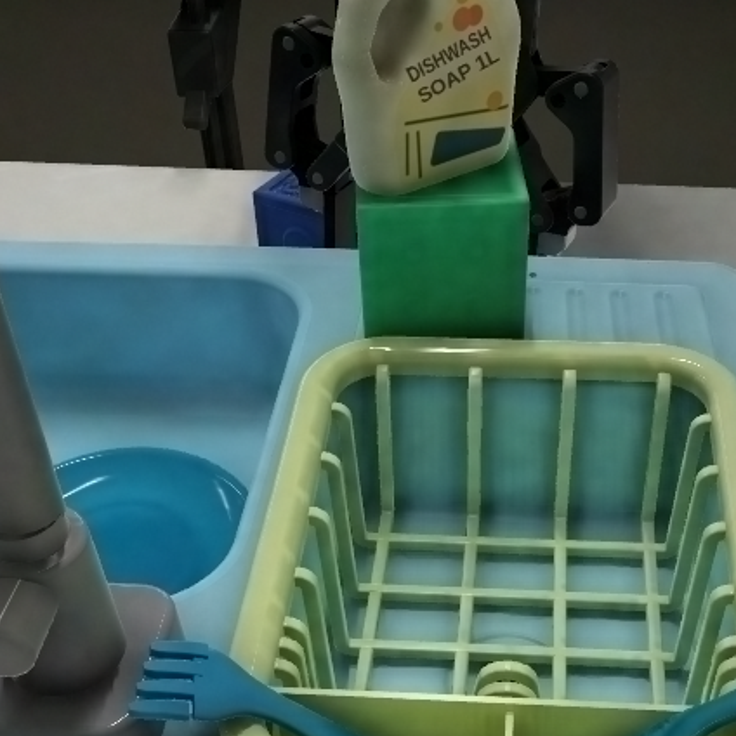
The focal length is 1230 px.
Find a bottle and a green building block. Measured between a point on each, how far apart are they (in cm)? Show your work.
Bottle: pixel (396, 108), depth ~ 36.3 cm
Green building block: pixel (446, 287), depth ~ 40.1 cm
Difference across the image ~ 4.7 cm
Depth difference = 40.1 - 36.3 = 3.8 cm
Straight-line distance = sqrt(difference across the image**2 + depth difference**2) = sqrt(4.7**2 + 3.8**2) = 6.0 cm
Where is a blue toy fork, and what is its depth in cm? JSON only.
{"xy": [221, 676], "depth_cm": 29.3}
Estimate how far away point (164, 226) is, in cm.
68.2
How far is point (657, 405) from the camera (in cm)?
40.3
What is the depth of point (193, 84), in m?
0.725
